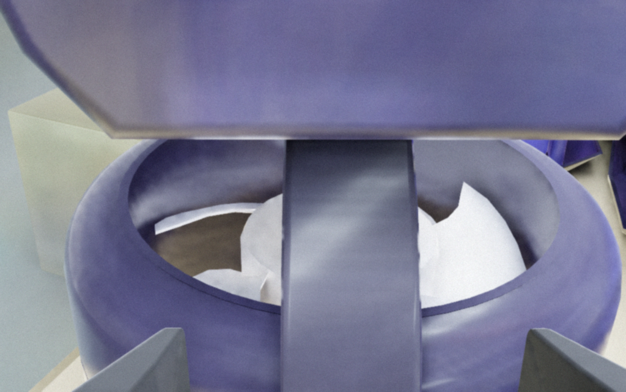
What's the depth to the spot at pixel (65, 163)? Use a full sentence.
Along the camera's viewing axis, the spot at pixel (65, 163) is 53.5 inches out.
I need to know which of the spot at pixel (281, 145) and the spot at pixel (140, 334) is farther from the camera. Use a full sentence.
Of the pair the spot at pixel (281, 145) and the spot at pixel (140, 334), the one farther out is the spot at pixel (281, 145).
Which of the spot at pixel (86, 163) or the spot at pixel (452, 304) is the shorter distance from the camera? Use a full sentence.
Of the spot at pixel (86, 163) and the spot at pixel (452, 304), the shallower in depth is the spot at pixel (452, 304).
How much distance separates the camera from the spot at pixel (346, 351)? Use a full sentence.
The z-distance from the camera to the spot at pixel (346, 351) is 5.2 inches.
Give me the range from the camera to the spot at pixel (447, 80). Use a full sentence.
The spot at pixel (447, 80) lies at roughly 3.6 inches from the camera.
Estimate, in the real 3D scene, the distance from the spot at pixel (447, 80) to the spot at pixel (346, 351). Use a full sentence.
The direct distance between the spot at pixel (447, 80) and the spot at pixel (346, 351) works out to 2.5 inches.
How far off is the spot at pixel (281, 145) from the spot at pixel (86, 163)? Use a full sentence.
A straight line from the spot at pixel (86, 163) to the spot at pixel (281, 145) would be 45.5 inches long.
